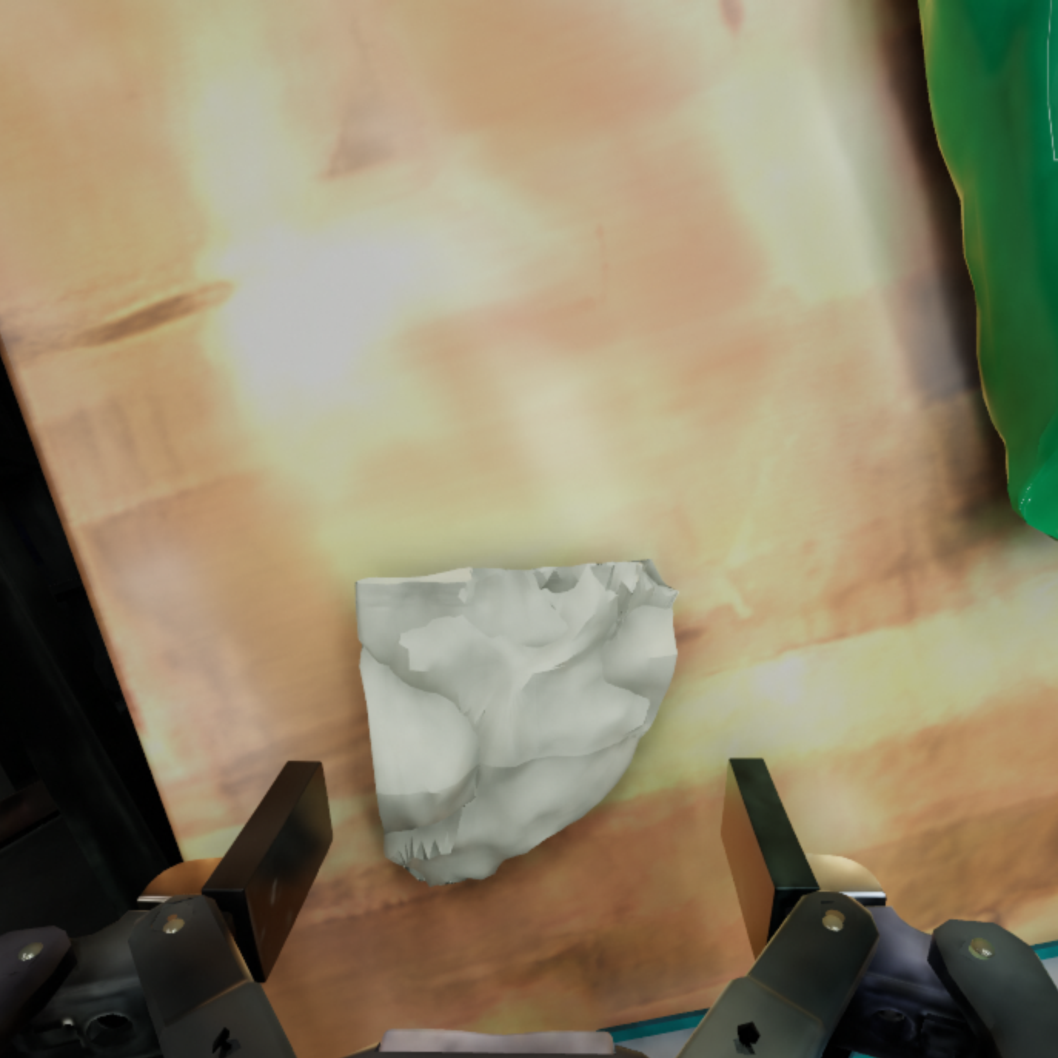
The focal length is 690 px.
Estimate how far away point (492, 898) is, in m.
0.175
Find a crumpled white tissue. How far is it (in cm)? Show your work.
Location: (518, 693)
Opposite edges: (369, 735), (660, 704)
Size in the image = sqrt((660 - 369)**2 + (735 - 704)**2) = 293 px
Real size ~ 6.6 cm
Distance from the camera = focal length * real size / size in the image = 690 * 6.6 / 293 = 15.5 cm
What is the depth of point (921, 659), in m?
0.169
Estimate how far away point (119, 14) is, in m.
0.152
